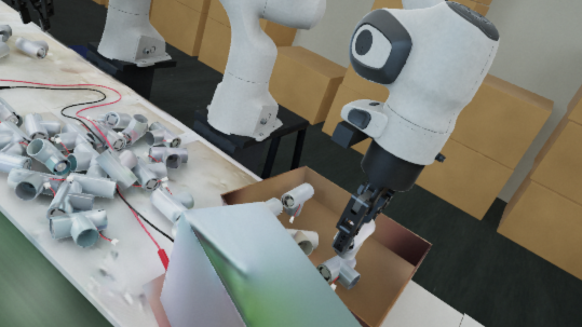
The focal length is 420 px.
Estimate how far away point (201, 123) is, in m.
1.075
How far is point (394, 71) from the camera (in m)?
0.501
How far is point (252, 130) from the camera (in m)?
1.043
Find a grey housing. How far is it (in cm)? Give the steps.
Pixel: (167, 137)
Endpoints: (146, 133), (176, 135)
Size in the image = √((176 − 146)² + (135 − 133)²) = 30 px
True size ≈ 6.7 cm
Distance = focal length × true size / size in the image = 420 × 6.7 / 30 = 93.8 cm
